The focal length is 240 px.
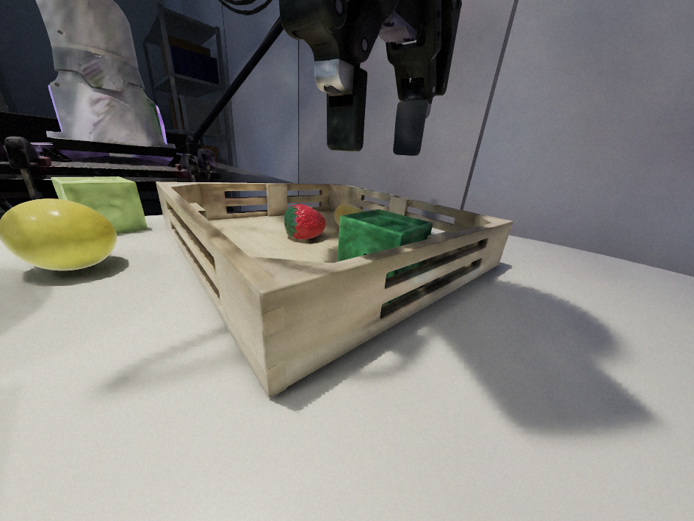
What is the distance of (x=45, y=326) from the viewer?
0.140m

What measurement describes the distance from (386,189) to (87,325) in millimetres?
1187

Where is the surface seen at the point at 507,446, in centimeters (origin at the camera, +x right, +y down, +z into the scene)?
(6.5, 7.4, 9.4)

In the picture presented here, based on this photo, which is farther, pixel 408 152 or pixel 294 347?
pixel 408 152

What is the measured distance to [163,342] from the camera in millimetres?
134

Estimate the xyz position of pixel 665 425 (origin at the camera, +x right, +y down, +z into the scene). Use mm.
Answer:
(148, 76, 105)

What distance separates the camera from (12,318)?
0.144 meters

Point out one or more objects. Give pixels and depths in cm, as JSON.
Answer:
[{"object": "wooden tray", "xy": [278, 298], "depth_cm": 9.1}, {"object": "red strawberry", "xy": [305, 220], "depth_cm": 27.1}, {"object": "yellow lemon", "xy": [83, 235], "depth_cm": 17.8}]

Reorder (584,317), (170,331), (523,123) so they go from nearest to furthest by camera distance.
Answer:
(170,331) < (584,317) < (523,123)

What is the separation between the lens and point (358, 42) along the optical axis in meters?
0.107

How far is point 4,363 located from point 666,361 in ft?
1.184

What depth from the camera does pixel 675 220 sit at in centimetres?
55.9

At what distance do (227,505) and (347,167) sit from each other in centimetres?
144.6

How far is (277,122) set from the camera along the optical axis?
1833 mm

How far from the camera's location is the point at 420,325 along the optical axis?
0.530 feet

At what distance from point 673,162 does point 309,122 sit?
157.7 cm

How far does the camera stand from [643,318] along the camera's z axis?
0.190 metres

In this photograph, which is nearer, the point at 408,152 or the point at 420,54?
the point at 420,54
